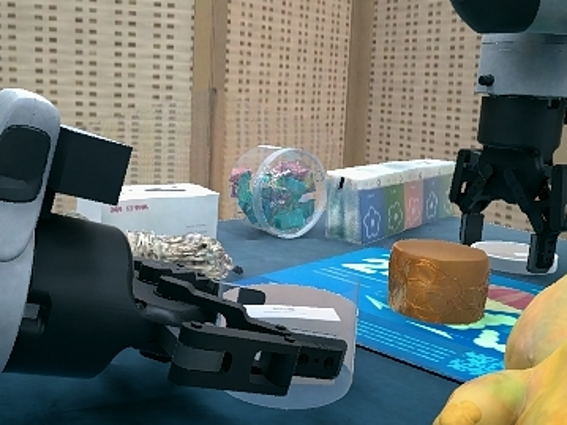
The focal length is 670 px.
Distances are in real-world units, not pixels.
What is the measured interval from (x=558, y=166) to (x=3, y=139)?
50.1 cm

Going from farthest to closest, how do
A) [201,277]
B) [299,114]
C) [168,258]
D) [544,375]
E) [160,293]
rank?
[299,114] → [168,258] → [201,277] → [160,293] → [544,375]

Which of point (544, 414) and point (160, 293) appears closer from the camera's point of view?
point (544, 414)

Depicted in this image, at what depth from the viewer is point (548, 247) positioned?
0.63 m

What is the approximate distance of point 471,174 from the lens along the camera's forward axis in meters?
0.73

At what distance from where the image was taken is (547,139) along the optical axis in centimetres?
63.2

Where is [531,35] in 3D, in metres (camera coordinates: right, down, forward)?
(0.217, -0.156, 0.609)

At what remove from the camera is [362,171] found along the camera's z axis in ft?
2.51

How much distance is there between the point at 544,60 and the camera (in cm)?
61.0

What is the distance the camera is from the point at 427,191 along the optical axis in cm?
86.3

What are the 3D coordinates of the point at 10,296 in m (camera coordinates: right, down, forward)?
(-0.107, 0.033, 0.254)

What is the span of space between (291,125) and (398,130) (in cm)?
24.7

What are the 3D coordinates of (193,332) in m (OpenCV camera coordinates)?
(-0.037, 0.050, 0.272)

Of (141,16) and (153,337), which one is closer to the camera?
(153,337)

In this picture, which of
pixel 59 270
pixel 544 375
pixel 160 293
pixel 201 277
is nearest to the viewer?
pixel 544 375

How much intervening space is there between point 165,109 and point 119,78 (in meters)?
0.09

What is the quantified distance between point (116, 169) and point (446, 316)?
30.4cm

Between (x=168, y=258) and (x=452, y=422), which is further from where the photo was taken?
(x=168, y=258)

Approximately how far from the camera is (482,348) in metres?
0.45

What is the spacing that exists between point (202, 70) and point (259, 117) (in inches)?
7.10

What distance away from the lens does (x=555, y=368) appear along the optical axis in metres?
0.24

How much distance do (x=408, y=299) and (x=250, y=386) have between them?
23.3 cm

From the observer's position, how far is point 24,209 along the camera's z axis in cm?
25.9
